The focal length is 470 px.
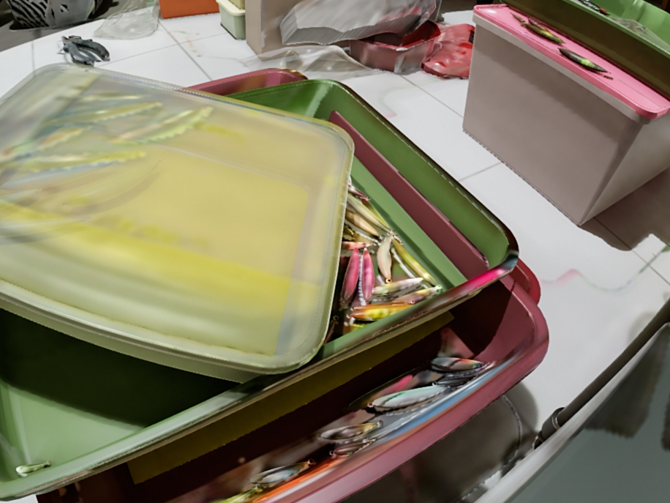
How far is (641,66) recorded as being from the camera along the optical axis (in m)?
0.432

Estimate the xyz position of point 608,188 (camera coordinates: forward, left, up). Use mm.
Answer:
(499, -334, 73)

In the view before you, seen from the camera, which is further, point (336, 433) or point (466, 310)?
point (466, 310)

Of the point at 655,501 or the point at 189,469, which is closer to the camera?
the point at 655,501

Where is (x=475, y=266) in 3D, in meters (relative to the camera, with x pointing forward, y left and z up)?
(0.330, -0.102, -0.011)

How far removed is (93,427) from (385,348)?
0.197 metres

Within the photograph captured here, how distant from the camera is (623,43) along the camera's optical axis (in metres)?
0.438

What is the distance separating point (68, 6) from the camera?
891 millimetres

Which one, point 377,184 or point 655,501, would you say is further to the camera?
point 377,184

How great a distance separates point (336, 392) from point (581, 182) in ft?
1.340

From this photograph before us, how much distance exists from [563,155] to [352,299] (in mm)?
372

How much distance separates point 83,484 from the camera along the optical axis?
207 millimetres

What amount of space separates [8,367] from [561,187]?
602 millimetres

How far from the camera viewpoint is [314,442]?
0.893 feet

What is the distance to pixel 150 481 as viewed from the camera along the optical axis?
0.245m

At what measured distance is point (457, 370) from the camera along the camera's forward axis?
0.999 ft

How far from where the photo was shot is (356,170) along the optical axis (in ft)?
1.363
